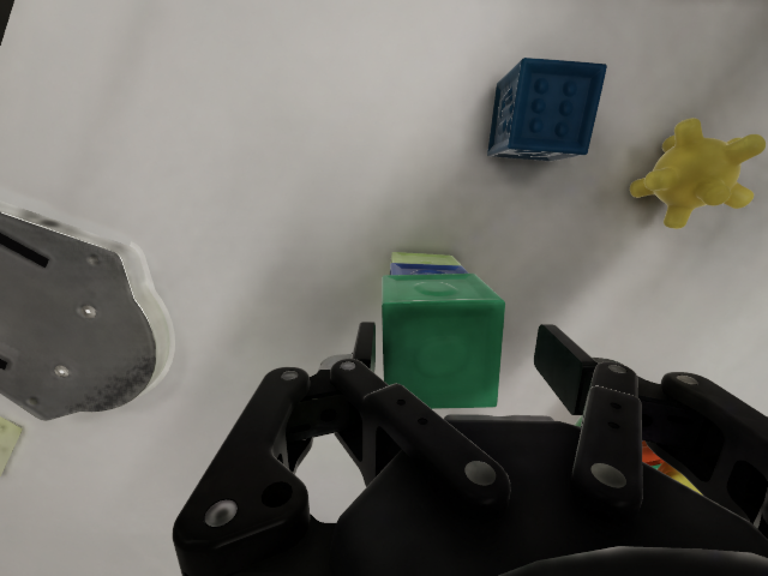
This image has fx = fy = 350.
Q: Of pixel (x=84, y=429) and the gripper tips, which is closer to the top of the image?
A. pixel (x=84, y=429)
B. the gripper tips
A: B
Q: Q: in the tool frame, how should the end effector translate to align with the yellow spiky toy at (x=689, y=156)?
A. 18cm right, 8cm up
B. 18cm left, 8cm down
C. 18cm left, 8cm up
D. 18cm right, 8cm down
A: A
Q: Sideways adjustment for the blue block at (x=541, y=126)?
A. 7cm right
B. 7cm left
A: A
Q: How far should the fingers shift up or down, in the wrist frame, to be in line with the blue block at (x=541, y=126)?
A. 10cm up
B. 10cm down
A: A
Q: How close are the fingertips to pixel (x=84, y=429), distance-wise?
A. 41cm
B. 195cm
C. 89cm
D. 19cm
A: A
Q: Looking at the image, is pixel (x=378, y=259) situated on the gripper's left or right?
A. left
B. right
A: A
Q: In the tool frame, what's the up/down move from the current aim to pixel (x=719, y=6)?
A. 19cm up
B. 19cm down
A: A
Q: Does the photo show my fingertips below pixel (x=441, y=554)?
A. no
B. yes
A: A
